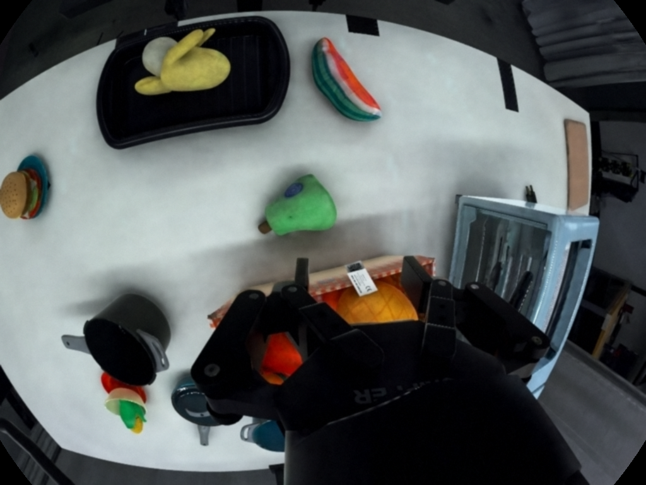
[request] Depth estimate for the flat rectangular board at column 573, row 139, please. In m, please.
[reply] 0.444 m
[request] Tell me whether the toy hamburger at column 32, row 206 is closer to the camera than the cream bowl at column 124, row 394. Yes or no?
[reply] yes
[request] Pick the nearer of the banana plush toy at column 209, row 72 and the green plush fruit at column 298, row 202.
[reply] the banana plush toy
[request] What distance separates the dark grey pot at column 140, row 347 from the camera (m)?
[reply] 0.321 m
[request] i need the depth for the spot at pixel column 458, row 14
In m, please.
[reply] 1.006 m
